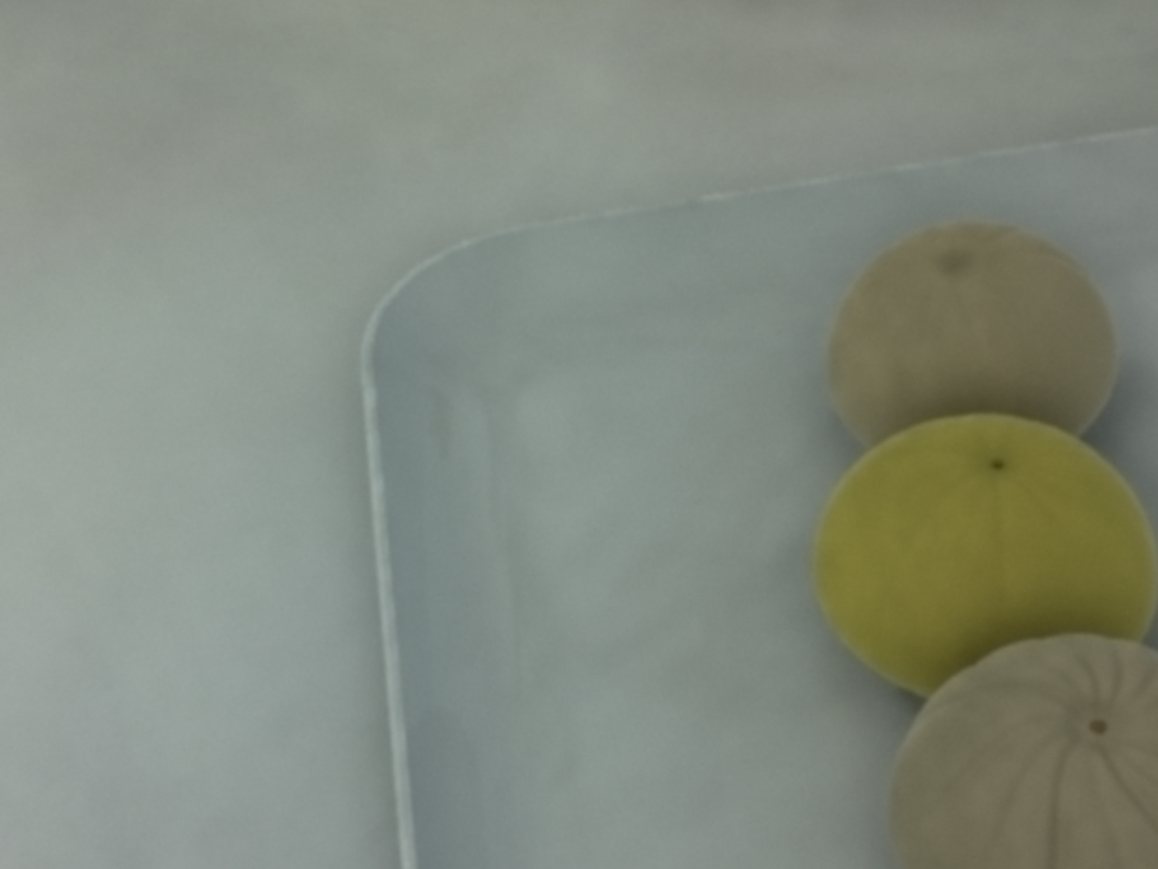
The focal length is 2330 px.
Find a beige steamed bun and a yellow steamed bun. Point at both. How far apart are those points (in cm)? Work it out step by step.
Beige steamed bun: at (1075, 771), depth ≈ 31.4 cm
Yellow steamed bun: at (920, 558), depth ≈ 35.5 cm
Gap across the image ≈ 3.0 cm
Depth gap = 35.5 - 31.4 = 4.1 cm
Distance = sqrt(gap across the image^2 + depth gap^2) = sqrt(3.0^2 + 4.1^2) = 5.1 cm
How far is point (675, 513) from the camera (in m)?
0.42
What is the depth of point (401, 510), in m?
0.41
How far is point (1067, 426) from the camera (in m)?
0.40
